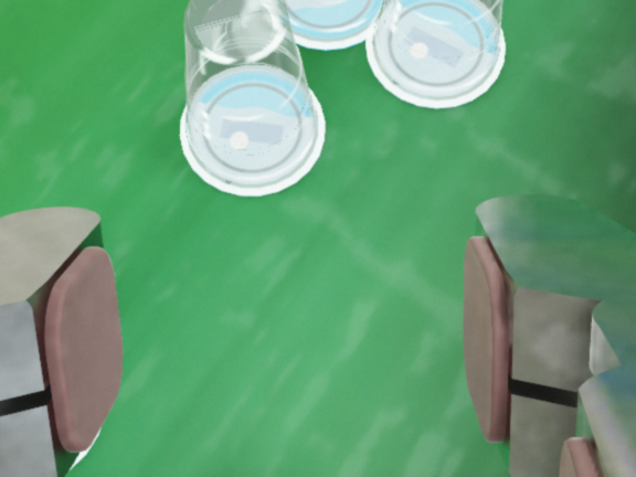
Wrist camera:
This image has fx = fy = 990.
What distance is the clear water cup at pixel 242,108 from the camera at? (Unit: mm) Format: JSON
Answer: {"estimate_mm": 367}
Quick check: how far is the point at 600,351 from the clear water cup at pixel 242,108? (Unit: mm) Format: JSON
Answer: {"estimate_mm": 256}
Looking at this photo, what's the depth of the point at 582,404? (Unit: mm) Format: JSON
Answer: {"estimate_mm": 111}
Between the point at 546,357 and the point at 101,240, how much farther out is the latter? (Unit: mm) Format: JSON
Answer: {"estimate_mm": 36}
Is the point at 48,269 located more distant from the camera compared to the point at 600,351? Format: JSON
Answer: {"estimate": true}
